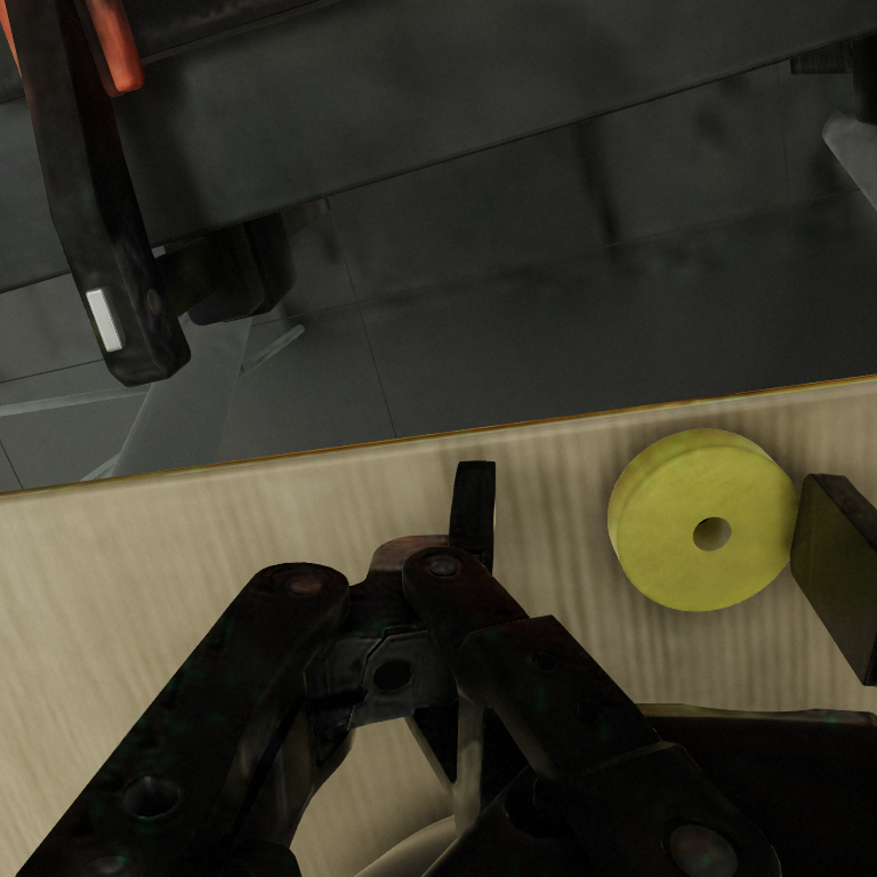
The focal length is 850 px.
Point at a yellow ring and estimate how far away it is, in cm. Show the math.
Pixel: (719, 561)
Edges: (620, 561), (787, 477)
Span in the image = √((787 - 620)² + (561 - 477)²) = 187 px
True span ≈ 3.6 cm
Distance = focal length × true span / span in the image = 850 × 3.6 / 187 = 16.4 cm
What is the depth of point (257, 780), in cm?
9.1
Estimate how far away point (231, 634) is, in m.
0.103
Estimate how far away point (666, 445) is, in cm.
16.5
